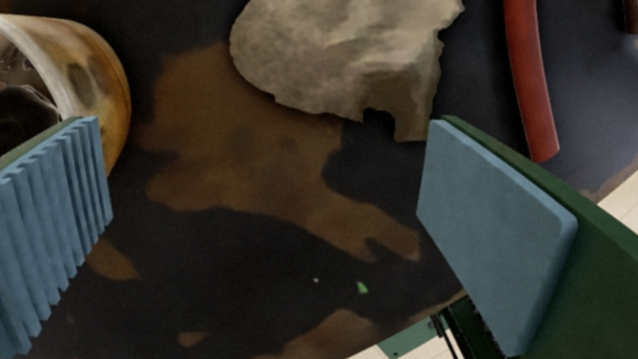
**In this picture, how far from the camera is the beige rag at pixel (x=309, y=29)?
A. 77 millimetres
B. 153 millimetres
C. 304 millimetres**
B

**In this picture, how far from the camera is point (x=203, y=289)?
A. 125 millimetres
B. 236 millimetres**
B

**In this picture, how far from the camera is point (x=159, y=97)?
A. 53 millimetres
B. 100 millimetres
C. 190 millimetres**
C

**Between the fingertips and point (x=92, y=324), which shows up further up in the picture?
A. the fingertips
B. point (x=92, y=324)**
A

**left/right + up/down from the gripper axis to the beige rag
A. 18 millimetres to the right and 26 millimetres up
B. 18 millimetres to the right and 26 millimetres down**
A

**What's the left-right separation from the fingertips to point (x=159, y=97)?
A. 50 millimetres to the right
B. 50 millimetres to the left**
B

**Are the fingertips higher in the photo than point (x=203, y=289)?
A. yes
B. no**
A

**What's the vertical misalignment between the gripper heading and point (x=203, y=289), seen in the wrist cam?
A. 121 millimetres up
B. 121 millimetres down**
B

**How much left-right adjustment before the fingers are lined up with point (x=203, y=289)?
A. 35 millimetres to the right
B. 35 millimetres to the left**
B

